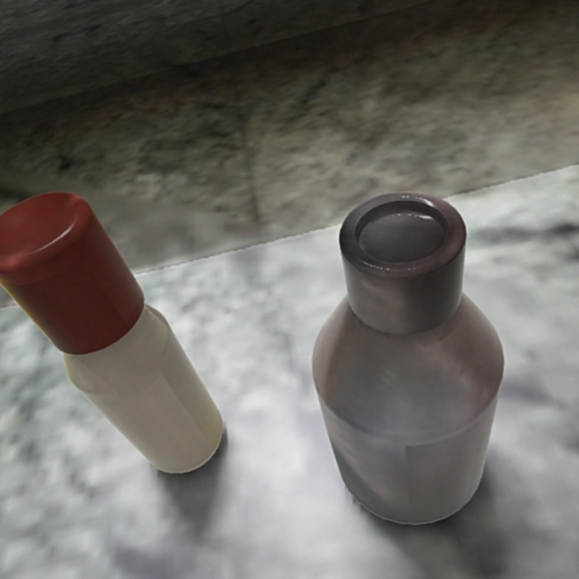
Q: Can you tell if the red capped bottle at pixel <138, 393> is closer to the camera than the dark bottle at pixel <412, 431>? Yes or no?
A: No.
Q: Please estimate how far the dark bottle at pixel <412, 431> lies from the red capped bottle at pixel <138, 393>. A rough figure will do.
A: 0.11 m.
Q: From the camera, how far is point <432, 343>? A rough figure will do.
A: 0.15 m.
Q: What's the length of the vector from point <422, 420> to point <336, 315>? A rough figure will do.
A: 0.04 m.
